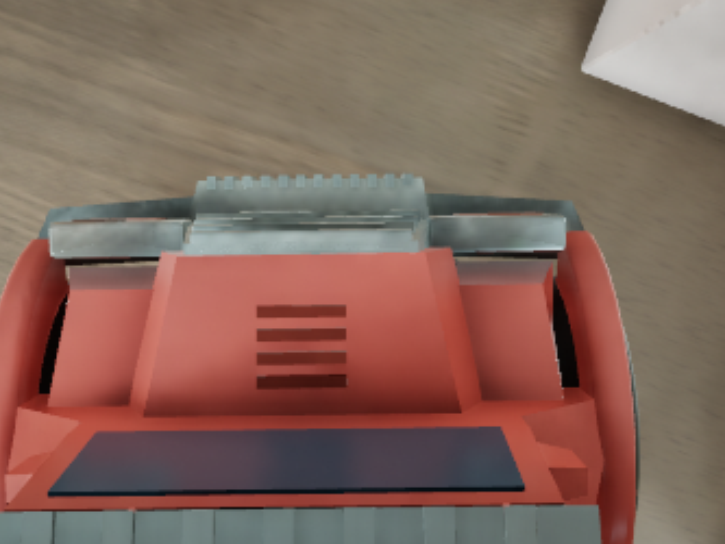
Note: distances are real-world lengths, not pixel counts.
| distance between the spot at pixel (445,129) and the spot at pixel (114,212) | 15.0 centimetres. |
| the spot at pixel (445,129) vs the spot at pixel (244,542) depth delta | 18.3 centimetres. |
| camera-to-spot at pixel (308,168) distance | 23.5 centimetres. |
| the spot at pixel (114,212) distance to camera | 9.6 centimetres. |
| which farther the spot at pixel (443,105) or the spot at pixel (364,412) | The spot at pixel (443,105). |
